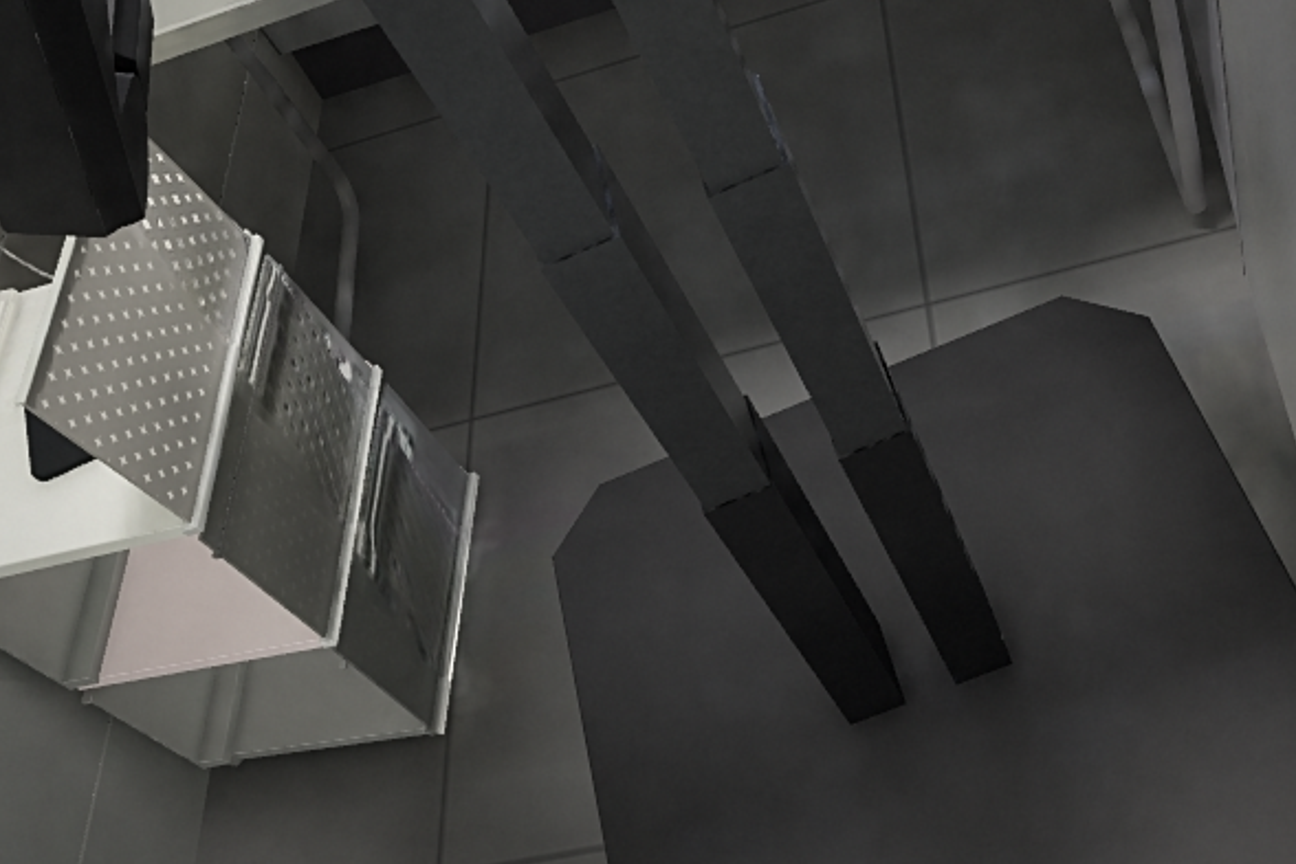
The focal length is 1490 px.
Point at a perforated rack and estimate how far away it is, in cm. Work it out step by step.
Position in the image: (212, 634)
Endpoints: (20, 661), (263, 242)
Apparent size = √((263 - 20)² + (661 - 242)²) = 484 px
Physical size ≈ 48.3 cm
Distance from the camera = focal length × physical size / apparent size = 1490 × 48.3 / 484 = 148.7 cm
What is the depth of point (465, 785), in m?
1.62
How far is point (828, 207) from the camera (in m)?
1.91
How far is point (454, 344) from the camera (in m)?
1.99
